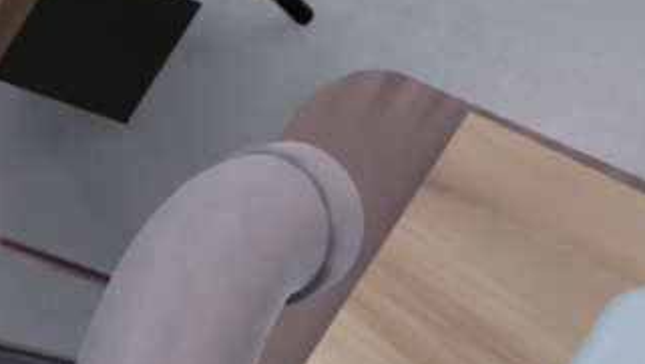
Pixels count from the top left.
Q1. How far is the spot at pixel 244,182 from where the picture was taken? (in cm) Leave out the unit.
A1. 10.8

Q2. I want to know how far the spot at pixel 280,244 is from the camera. (in cm) Leave out the unit.
A2. 10.6

Q3. Give me the range from the camera to the spot at pixel 318,161. (in cm) Leave out the unit.
A3. 11.9

Q4. Okay, the spot at pixel 607,342 versus the spot at pixel 147,350: which one's closer to the camera?
A4. spot at pixel 147,350

